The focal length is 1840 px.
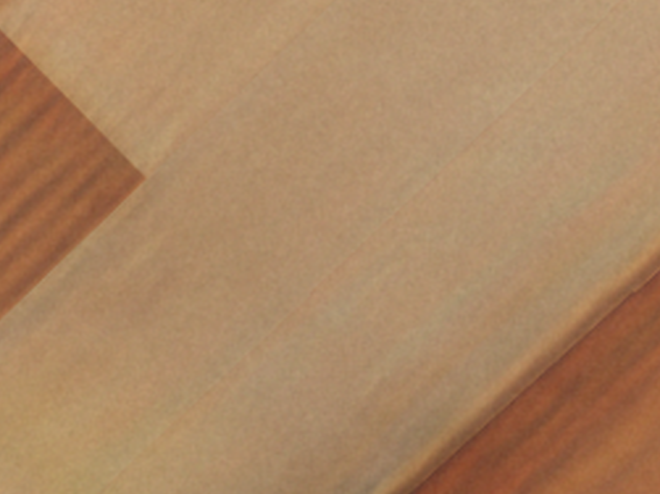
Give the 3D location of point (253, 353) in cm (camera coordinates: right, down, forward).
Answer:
(-1.1, 1.6, 27.4)

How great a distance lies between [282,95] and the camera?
26.7 cm

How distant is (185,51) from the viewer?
266 millimetres

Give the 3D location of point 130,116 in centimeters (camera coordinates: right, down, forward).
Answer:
(-2.9, -1.9, 26.8)

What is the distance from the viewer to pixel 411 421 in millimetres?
275

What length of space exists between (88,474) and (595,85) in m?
0.095

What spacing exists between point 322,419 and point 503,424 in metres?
0.027

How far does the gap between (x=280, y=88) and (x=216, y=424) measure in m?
0.051

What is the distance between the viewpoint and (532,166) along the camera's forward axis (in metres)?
0.267

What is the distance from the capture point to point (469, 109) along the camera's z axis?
0.266 meters

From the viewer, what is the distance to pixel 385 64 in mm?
265

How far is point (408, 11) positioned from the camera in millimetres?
264

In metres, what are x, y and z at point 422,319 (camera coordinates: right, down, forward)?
(0.014, 0.011, 0.272)

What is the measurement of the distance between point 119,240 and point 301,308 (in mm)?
28

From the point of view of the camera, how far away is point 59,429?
0.277 meters

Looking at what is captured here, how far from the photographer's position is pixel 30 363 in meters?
0.275

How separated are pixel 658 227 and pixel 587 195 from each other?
12 mm
